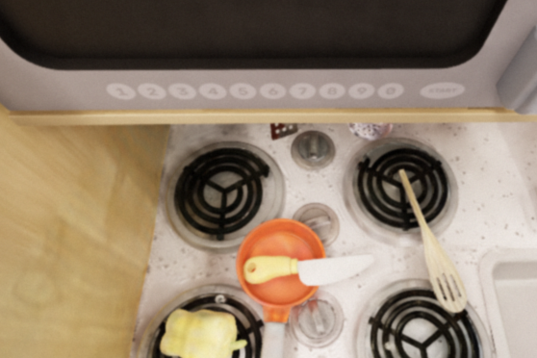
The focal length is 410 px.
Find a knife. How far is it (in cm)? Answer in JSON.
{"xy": [320, 268], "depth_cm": 39.6}
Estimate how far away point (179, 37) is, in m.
0.19
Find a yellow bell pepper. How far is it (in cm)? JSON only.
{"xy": [214, 329], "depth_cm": 33.6}
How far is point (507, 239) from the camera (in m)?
0.45
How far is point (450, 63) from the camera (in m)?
0.21
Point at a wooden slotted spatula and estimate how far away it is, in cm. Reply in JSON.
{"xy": [434, 259], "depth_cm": 41.7}
